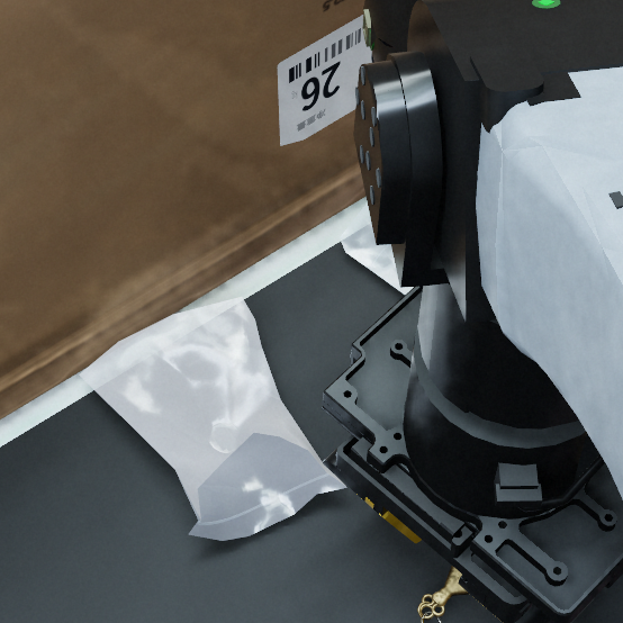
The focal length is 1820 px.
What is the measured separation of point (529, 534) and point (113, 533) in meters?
0.171

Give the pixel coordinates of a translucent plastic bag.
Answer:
(269, 469)

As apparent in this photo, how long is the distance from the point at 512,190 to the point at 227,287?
34.6 cm

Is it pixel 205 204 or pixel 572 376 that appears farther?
pixel 205 204

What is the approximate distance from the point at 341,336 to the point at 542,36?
31.2 cm

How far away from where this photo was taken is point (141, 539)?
24.87 inches

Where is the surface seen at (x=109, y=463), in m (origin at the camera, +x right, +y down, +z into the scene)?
(-0.072, 0.054, 0.646)

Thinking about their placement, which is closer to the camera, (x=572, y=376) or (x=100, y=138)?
(x=572, y=376)

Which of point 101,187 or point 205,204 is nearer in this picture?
point 101,187

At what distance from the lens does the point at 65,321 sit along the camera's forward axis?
63.2cm

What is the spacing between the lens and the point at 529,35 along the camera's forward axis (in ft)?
1.224

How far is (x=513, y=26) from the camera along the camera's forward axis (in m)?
0.377

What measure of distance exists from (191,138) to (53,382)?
0.113 meters

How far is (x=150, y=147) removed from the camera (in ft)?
1.931

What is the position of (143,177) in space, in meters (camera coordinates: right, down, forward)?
(-0.056, -0.044, 0.598)

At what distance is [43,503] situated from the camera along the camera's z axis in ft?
2.093

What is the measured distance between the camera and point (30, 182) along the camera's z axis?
22.08 inches

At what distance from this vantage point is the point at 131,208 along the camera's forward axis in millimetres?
607
